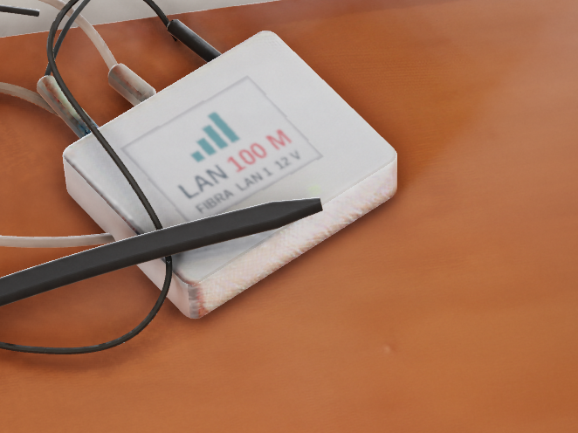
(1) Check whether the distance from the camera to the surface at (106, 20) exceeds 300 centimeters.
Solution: no
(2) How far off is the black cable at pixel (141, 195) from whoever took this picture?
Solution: 145 centimeters
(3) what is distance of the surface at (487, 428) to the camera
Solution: 143 centimeters
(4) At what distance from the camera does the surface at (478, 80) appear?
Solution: 154 centimeters
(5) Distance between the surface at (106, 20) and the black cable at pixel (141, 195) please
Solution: 16 centimeters
